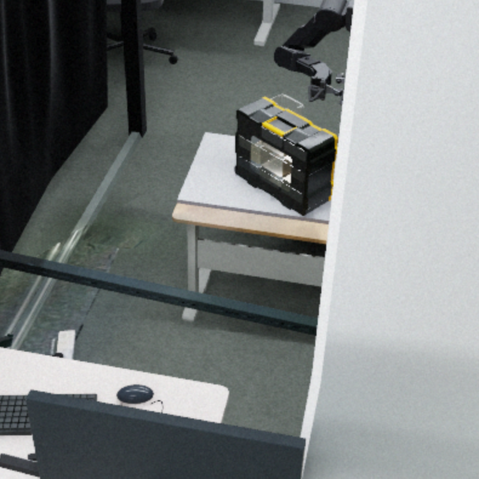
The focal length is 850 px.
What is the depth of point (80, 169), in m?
4.492
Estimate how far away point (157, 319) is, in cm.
361.5
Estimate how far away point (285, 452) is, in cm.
180.7
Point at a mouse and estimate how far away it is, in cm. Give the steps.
Location: (136, 393)
Edges: (116, 394), (153, 394)
Apparent span = 153 - 116 = 37 px
True span ≈ 10.1 cm
Distance = focal length · true span / apparent span = 850 · 10.1 / 37 = 232.0 cm
